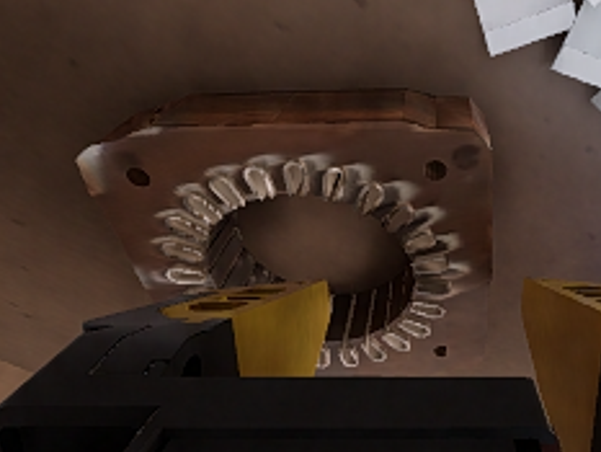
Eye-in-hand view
| lens-to-point at <125, 158> distance | 145 mm. |
| lens-to-point at <179, 91> distance | 154 mm. |
| lens-to-point at <140, 339> distance | 78 mm. |
| lens-to-point at <561, 189> distance | 134 mm. |
| lens-to-point at <210, 3> distance | 132 mm. |
| lens-to-point at <47, 40> distance | 156 mm. |
